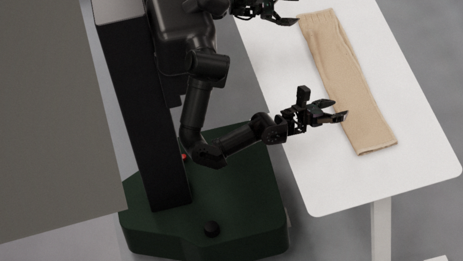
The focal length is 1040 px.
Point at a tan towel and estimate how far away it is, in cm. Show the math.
Position in the image: (347, 88)
Edges: (325, 90), (362, 72)
Apparent size = √((362 − 325)² + (90 − 72)²) = 41 px
Real size ≈ 17.2 cm
Depth = focal length × real size / apparent size = 1040 × 17.2 / 41 = 436.3 cm
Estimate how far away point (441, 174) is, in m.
3.846
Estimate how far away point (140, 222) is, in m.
4.387
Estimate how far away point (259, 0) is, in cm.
407.2
